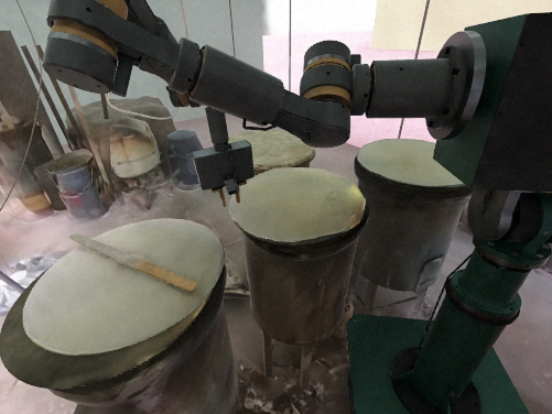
**Is the long wooden spreader at (142, 267) less than 900 millimeters out from the lens? (yes/no)**
yes

**Next: depth of the dark drum at (288, 294) minus depth of the dark round disc at (23, 349). In millimetres, please.**
367 millimeters

**Report the point-to-point distance between the long wooden spreader at (142, 267) and the pale round sheet at (278, 193). In millimetres, please.**
429 millimeters

